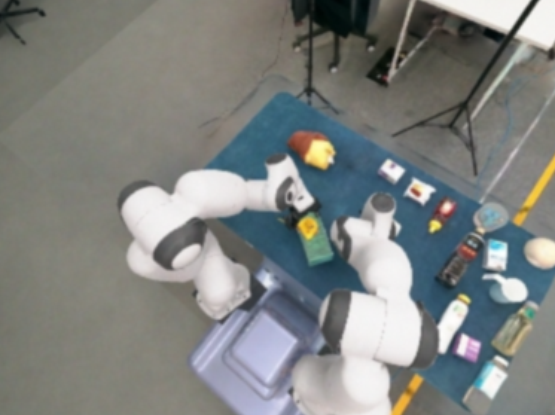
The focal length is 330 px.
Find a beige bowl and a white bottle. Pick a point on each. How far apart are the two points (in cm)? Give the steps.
Beige bowl: at (540, 250), depth ≈ 119.5 cm
White bottle: at (445, 329), depth ≈ 111.9 cm
Offset in the image plane ≈ 46.6 cm
Depth offset = 119.5 - 111.9 = 7.6 cm
Straight-line distance = √(offset in the image plane² + depth offset²) = √(46.6² + 7.6²) = 47.2 cm
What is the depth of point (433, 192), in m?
1.36
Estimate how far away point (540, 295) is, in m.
1.19
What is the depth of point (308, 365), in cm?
81.5
